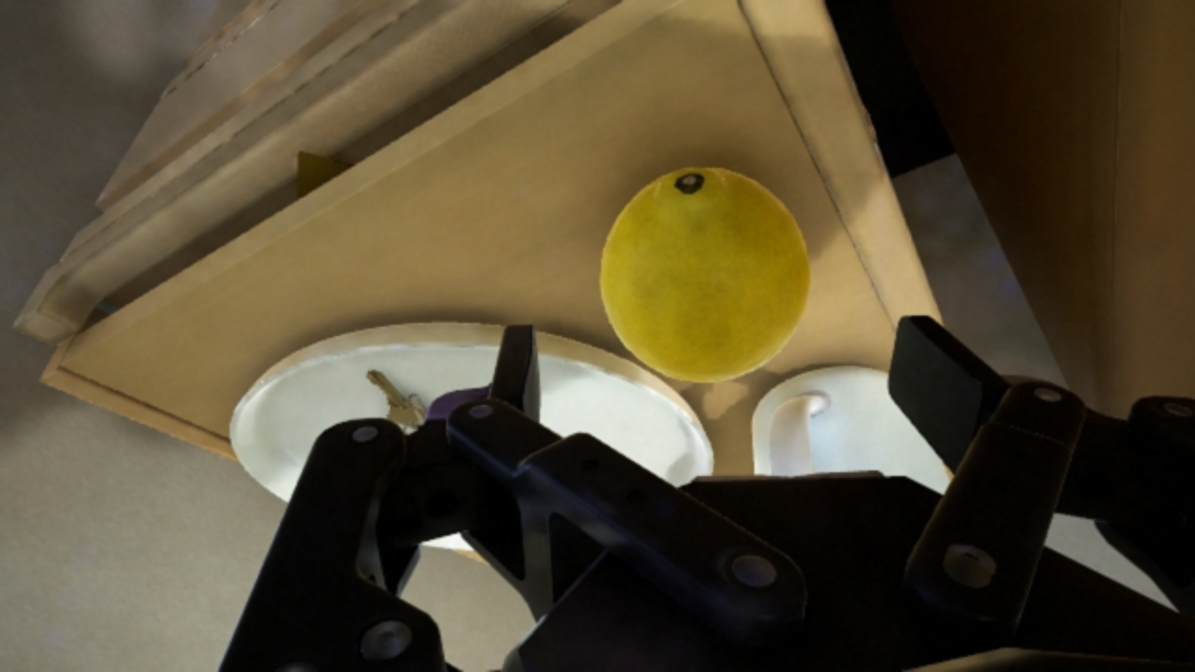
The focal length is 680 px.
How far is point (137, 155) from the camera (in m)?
0.391
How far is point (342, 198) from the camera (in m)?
0.246
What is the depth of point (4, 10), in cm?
47.9
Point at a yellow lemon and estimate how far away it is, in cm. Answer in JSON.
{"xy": [691, 277], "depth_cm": 19.4}
